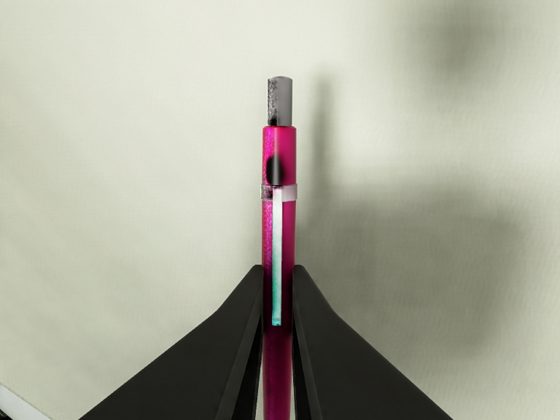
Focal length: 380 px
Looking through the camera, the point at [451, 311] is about 6.2 inches away.
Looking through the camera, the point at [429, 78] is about 5.6 inches away.
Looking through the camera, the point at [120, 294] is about 6.3 inches away.
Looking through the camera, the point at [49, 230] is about 6.1 inches away.
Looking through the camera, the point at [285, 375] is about 4.5 inches away.
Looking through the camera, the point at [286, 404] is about 4.6 inches away.
